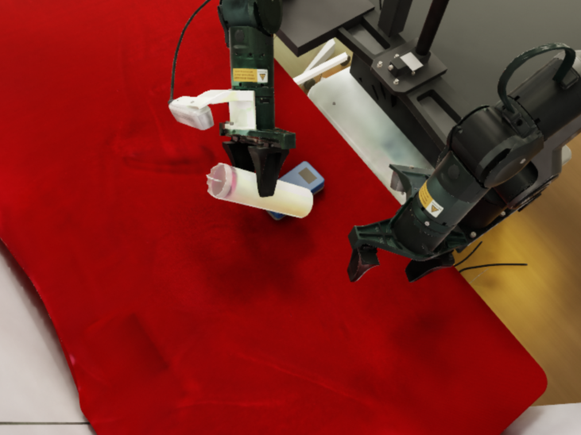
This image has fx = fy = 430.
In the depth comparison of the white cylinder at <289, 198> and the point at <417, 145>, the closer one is the white cylinder at <289, 198>.
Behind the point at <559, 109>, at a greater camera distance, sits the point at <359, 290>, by 32.7 centimeters.
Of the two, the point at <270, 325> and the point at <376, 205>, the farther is the point at <376, 205>.
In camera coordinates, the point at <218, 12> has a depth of 57.5 centimeters.
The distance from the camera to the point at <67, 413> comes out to 58.5 centimeters.
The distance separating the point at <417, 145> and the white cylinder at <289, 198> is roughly 49.5 centimeters.
